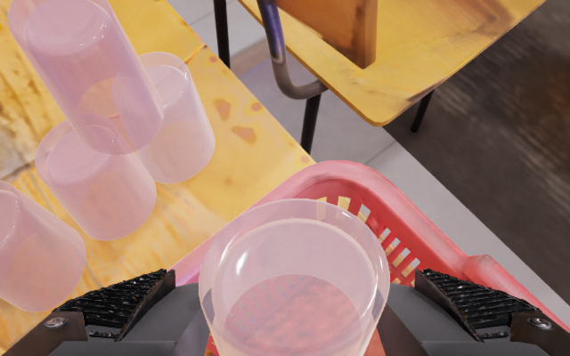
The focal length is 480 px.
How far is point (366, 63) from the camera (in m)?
0.43
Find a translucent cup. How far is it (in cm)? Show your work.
Position in the image: (322, 271)
Edges: (198, 277), (389, 277)
Apparent size = 389 − 198 = 191 px
True size ≈ 5.4 cm
Distance from the camera = focal length × true size ÷ apparent size = 480 × 5.4 ÷ 191 = 13.6 cm
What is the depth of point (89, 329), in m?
0.12
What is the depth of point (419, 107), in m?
1.02
